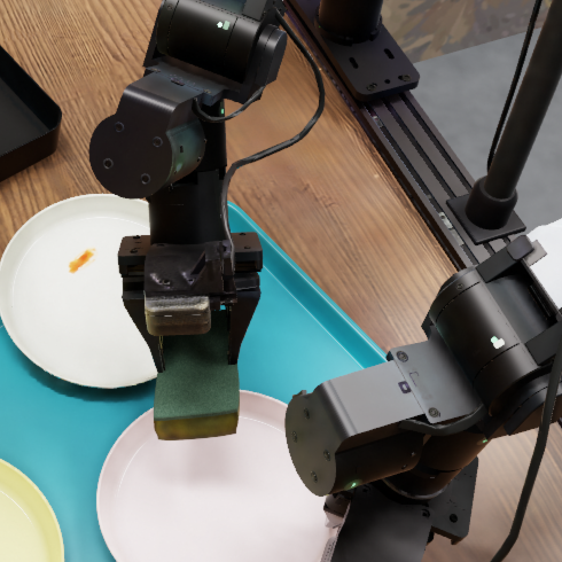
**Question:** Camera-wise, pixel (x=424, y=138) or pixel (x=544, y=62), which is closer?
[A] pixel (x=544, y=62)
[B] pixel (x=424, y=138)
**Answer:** A

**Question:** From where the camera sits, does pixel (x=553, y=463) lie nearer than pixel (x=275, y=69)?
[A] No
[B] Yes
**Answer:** A

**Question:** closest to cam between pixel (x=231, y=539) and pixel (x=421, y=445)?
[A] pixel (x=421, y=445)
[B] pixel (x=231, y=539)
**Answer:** A

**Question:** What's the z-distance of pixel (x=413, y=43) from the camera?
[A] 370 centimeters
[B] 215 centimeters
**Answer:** B

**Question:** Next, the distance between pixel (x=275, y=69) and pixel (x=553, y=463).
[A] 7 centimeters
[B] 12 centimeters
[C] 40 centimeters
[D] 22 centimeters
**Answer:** C

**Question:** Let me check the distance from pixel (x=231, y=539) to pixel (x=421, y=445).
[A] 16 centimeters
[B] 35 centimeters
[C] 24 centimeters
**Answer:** C

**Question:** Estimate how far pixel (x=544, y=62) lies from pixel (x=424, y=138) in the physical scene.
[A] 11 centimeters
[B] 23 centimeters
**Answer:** B

